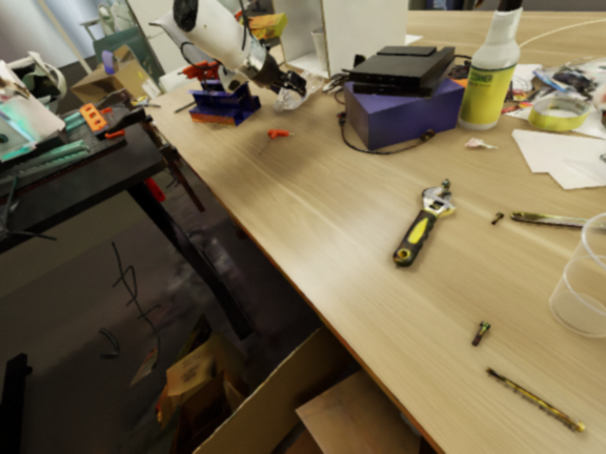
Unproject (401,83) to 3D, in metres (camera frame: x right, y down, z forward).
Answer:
(0.183, -0.270, 0.515)

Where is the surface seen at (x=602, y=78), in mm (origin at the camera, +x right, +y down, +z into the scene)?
(587, -293, 549)

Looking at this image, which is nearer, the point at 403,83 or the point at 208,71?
the point at 403,83

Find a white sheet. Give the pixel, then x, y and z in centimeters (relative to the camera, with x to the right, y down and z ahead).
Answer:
(544, 156), at (40.2, -11.9, 46.4)

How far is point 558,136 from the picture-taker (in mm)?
491

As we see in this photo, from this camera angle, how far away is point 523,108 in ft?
1.858

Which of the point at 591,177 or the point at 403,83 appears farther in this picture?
the point at 403,83

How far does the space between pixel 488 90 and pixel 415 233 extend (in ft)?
1.069

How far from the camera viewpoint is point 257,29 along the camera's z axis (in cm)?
61.2

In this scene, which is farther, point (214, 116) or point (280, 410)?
point (214, 116)

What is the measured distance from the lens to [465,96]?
531 millimetres

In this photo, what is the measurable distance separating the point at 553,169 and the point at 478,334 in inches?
12.85

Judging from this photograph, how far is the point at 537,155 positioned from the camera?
0.469 metres

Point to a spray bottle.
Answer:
(497, 57)

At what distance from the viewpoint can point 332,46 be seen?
777 millimetres

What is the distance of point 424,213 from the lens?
1.352ft

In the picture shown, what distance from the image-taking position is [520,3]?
16.55 inches

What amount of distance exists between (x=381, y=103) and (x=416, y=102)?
6.2cm

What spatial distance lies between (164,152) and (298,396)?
0.722 metres
